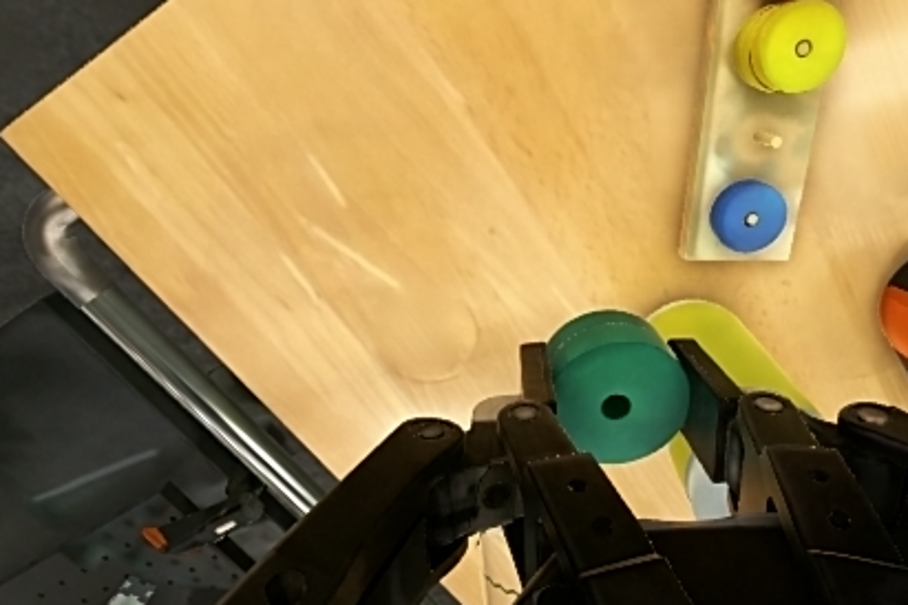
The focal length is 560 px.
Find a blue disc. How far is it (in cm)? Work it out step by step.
Pixel: (738, 230)
Opposite edges: (721, 242), (775, 188)
Size in the image = √((775 − 721)² + (242 − 188)²) = 76 px
Real size ≈ 3.7 cm
Depth = focal length × real size / size in the image = 560 × 3.7 / 76 = 27.3 cm
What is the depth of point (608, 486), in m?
0.08
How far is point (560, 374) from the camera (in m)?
0.14
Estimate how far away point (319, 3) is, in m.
0.26
